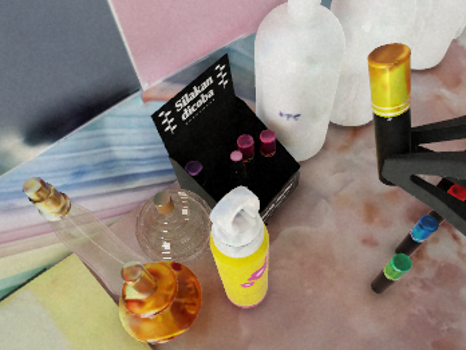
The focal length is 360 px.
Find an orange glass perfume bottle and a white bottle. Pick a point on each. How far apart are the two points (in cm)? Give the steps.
Orange glass perfume bottle: pixel (145, 311), depth ≈ 30.3 cm
White bottle: pixel (283, 106), depth ≈ 39.5 cm
Gap in the image plane ≈ 23.5 cm
Depth gap = 39.5 − 30.3 = 9.2 cm
Total distance = √(gap in the image plane² + depth gap²) = √(23.5² + 9.2²) = 25.2 cm
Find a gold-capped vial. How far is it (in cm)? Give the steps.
Position in the image: (391, 105)
Edges: (372, 114), (411, 114)
Span in pixels = 411 − 372 = 39 px
True span ≈ 1.9 cm
Distance = focal length × true span / span in pixels = 360 × 1.9 / 39 = 17.5 cm
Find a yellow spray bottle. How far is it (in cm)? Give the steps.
Position in the image: (251, 270)
Edges: (218, 268), (267, 260)
Span in pixels = √((267 − 218)² + (268 − 260)²) = 50 px
True span ≈ 4.1 cm
Distance = focal length × true span / span in pixels = 360 × 4.1 / 50 = 29.5 cm
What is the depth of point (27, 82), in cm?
26.0
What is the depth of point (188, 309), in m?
0.339
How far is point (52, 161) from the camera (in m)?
0.321
